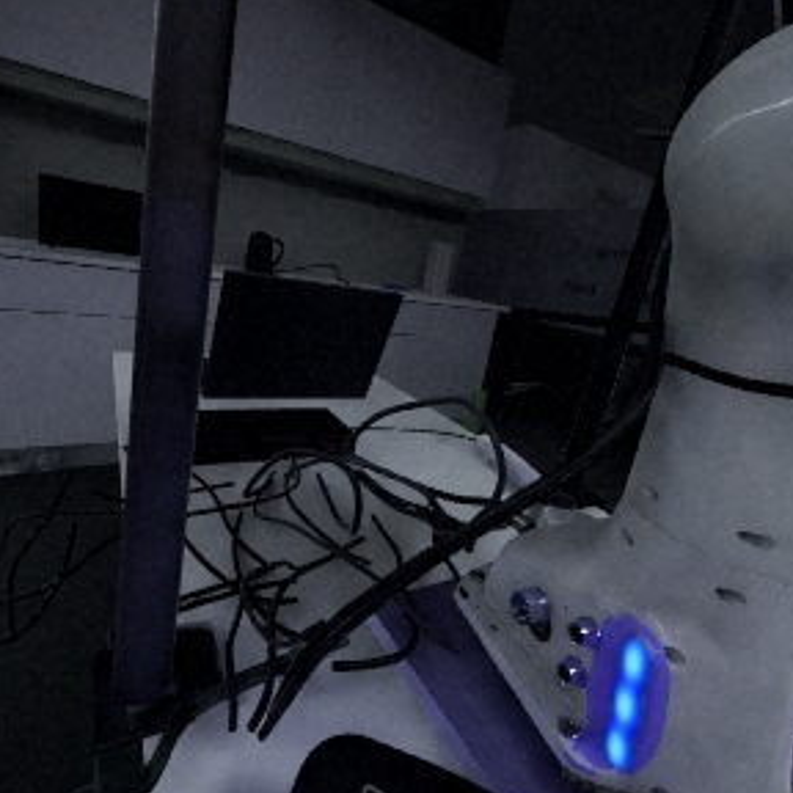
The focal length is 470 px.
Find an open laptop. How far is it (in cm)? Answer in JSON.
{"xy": [337, 331], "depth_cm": 87.7}
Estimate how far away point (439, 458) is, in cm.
75.7
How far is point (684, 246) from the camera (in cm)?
21.7
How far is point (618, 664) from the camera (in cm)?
26.9
